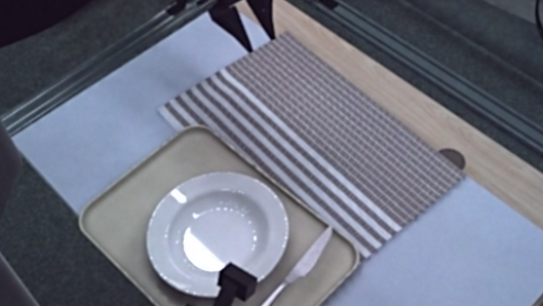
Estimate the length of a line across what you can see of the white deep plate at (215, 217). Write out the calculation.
Physical size ≈ 21.2 cm
Opposite edges: (149, 256), (285, 209)
Size in pixels = sqrt((285 - 149)^2 + (256 - 209)^2) = 144 px
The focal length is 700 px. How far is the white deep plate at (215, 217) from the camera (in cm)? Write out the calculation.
Depth = focal length * physical size / size in pixels = 700 * 21.2 / 144 = 103.1 cm
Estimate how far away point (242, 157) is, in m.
1.146
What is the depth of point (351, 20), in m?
2.319
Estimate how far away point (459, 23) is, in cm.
232.0
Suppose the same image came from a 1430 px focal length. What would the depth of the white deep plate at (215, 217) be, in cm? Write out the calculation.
Depth = focal length * physical size / size in pixels = 1430 * 21.2 / 144 = 210.5 cm
